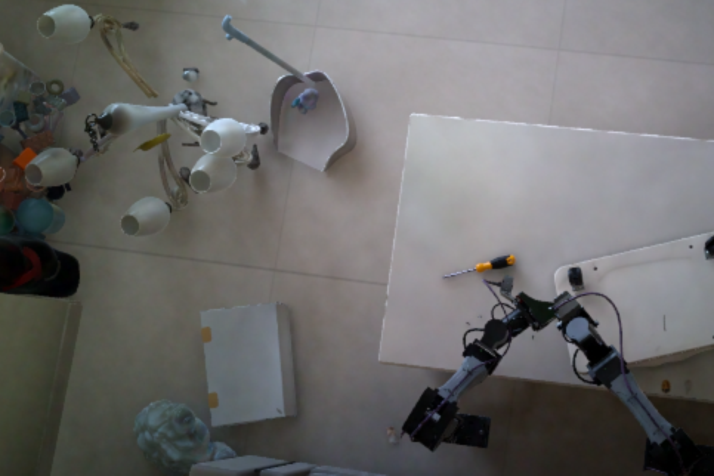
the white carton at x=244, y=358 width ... 0.8 feet.
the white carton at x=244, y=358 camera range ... 12.0 feet.
